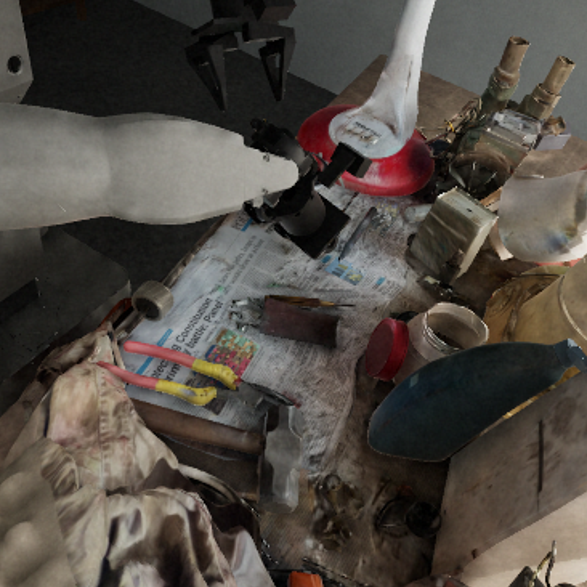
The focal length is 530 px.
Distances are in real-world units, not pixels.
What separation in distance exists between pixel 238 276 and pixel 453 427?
0.35 m

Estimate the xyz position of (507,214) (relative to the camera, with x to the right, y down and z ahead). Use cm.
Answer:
(30.1, -11.0, 76.0)

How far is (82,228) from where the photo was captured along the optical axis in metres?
1.79

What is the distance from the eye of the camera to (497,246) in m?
0.82

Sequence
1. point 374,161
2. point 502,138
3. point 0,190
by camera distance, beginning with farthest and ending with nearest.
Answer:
point 374,161 → point 502,138 → point 0,190

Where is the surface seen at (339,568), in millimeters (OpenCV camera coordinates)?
(43, 261, 493)

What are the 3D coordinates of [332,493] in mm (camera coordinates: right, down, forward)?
(39, 199, 520)

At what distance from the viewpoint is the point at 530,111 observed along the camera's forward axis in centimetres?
90.7

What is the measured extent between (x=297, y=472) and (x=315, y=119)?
67.5 centimetres

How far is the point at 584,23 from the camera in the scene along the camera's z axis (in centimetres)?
208.9

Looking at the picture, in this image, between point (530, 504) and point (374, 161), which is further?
point (374, 161)

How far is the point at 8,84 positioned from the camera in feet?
2.73

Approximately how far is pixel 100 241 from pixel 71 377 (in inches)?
52.68

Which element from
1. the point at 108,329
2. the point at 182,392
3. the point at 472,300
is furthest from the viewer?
the point at 472,300

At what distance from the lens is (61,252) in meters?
1.36

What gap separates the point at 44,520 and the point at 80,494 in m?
0.03

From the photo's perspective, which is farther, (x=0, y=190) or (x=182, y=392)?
(x=182, y=392)

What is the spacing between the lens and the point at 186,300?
2.245 ft

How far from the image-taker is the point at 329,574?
48.7 centimetres

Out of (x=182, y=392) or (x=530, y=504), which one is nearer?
(x=530, y=504)

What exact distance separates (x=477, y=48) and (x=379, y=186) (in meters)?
1.78

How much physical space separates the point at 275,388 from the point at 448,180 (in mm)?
466

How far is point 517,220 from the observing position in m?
0.75
